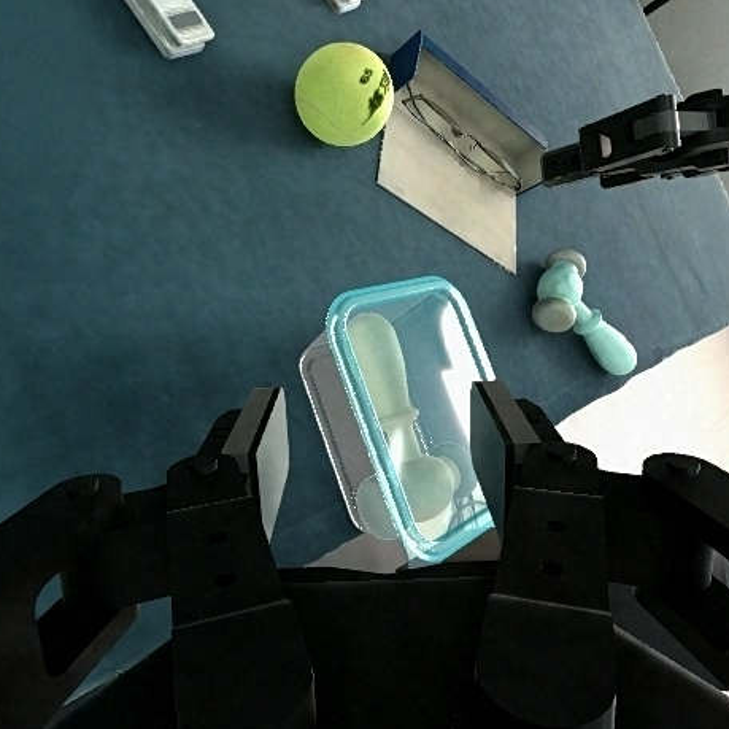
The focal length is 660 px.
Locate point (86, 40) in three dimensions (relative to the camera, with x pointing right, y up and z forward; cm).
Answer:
(-15.3, 17.9, 35.2)

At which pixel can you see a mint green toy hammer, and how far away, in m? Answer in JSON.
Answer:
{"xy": [601, 337], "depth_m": 0.577}

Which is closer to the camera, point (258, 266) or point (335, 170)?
point (258, 266)

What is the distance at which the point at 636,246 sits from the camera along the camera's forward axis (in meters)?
0.740

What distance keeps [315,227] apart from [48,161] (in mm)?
162

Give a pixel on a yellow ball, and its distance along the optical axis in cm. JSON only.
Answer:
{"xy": [354, 81], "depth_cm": 40.1}

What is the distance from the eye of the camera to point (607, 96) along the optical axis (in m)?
0.823

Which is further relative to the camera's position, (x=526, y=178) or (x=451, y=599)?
(x=526, y=178)

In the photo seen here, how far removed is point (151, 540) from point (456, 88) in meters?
0.533

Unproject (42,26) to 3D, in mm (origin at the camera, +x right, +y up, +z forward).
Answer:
(-170, 179, 337)

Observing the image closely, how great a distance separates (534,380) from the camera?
0.534m

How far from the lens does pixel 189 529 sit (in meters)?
0.088

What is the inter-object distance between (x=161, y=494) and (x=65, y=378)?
0.207m

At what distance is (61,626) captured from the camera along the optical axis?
0.355ft

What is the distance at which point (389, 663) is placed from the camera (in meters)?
0.073

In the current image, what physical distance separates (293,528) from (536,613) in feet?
0.977

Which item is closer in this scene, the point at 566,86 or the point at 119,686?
the point at 119,686

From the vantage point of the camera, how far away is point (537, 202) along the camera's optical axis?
623 mm

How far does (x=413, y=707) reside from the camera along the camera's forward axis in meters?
0.067

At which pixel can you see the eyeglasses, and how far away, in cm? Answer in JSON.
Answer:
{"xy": [450, 121], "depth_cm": 51.4}

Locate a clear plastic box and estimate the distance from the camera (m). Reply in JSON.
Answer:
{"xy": [324, 401], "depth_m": 0.366}
